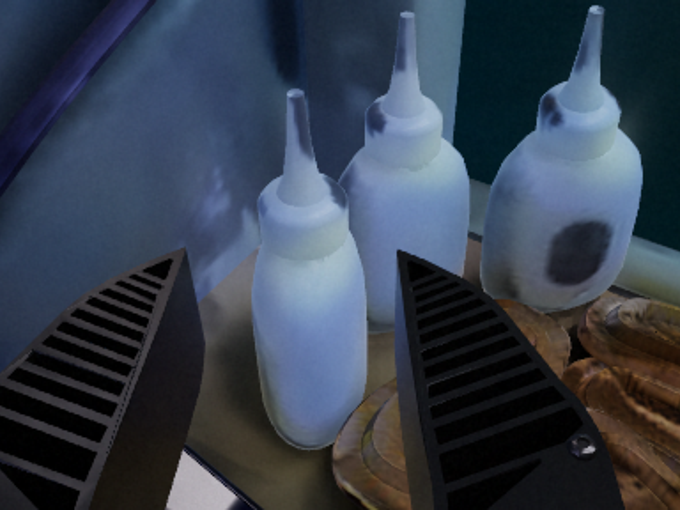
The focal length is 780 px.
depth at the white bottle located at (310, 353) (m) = 0.187
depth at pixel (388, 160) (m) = 0.209
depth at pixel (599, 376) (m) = 0.220
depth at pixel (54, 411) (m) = 0.108
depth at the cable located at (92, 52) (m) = 0.175
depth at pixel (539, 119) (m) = 0.209
